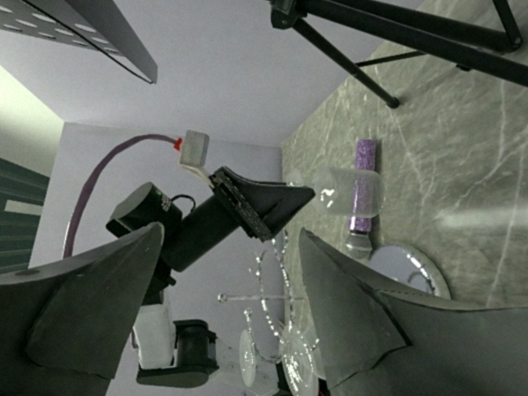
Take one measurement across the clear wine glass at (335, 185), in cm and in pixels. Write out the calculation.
Physical size ≈ 6.5 cm
Edge pixels: (334, 215), (337, 167)
Apparent size = √((337 − 334)² + (215 − 167)²) = 48 px
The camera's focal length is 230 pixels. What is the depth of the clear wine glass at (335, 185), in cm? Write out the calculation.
Distance from the camera = focal length × physical size / apparent size = 230 × 6.5 / 48 = 31.1 cm
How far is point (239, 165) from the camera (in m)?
1.01
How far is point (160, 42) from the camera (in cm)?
50.6
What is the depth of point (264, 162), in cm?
104.3
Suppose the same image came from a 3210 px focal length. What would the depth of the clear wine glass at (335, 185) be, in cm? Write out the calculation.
Distance from the camera = focal length × physical size / apparent size = 3210 × 6.5 / 48 = 434.7 cm
